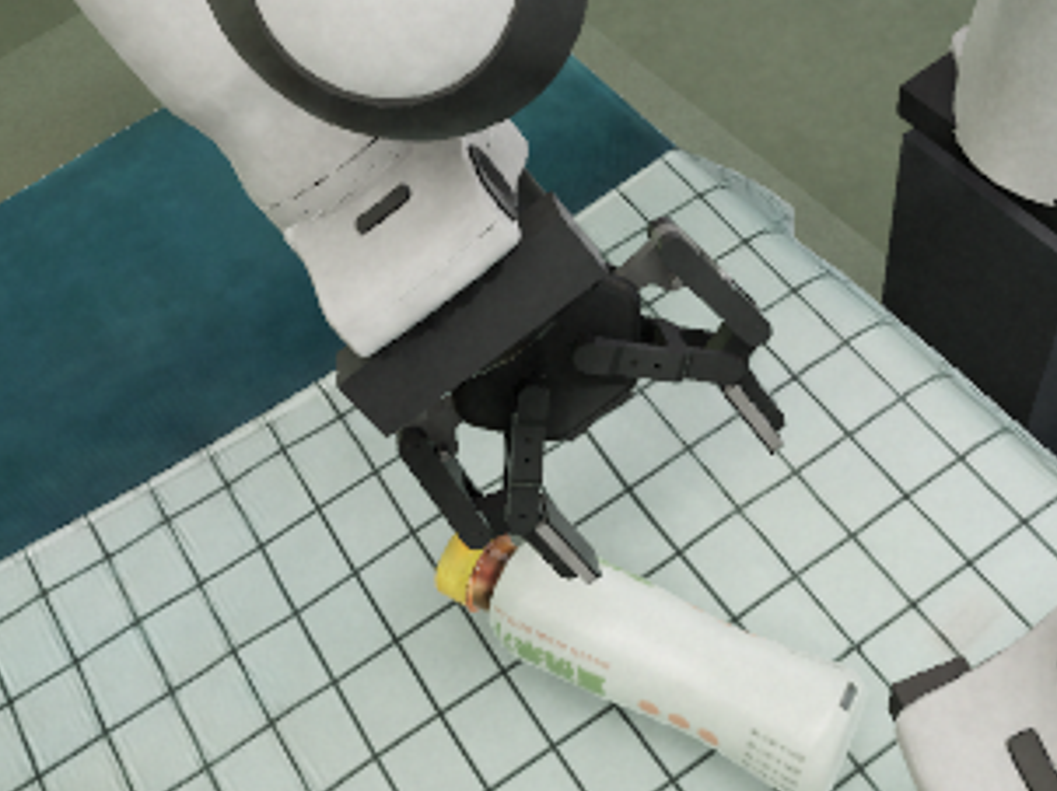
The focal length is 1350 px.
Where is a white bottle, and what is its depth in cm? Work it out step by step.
Pixel: (638, 638)
Opposite edges: (476, 560), (850, 748)
Size in the image = √((850 - 476)² + (748 - 560)²) = 419 px
Physical size ≈ 19.5 cm
Depth = focal length · physical size / size in the image = 1350 · 19.5 / 419 = 62.8 cm
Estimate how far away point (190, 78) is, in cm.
42.7
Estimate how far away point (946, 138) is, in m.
0.84
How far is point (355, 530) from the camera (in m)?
0.74
